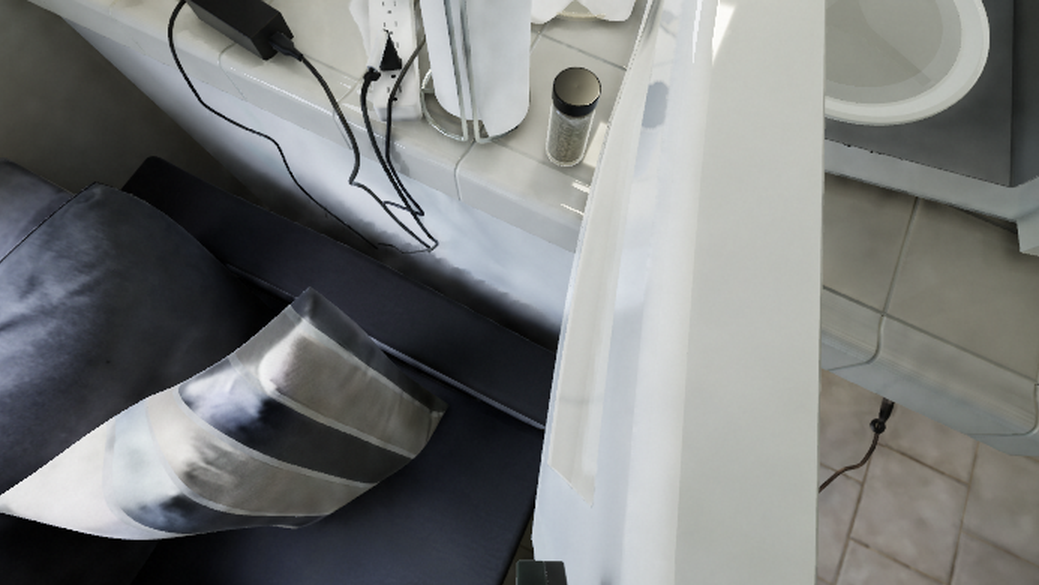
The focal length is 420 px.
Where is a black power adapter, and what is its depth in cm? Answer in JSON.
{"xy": [255, 21], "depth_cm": 45.5}
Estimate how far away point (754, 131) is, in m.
0.11
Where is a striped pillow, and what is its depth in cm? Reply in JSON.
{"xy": [230, 452], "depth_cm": 52.2}
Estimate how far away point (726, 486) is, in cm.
9.0
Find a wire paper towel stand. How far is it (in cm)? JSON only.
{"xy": [425, 90], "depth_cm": 46.6}
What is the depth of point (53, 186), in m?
0.62
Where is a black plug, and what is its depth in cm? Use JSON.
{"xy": [386, 47], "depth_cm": 42.4}
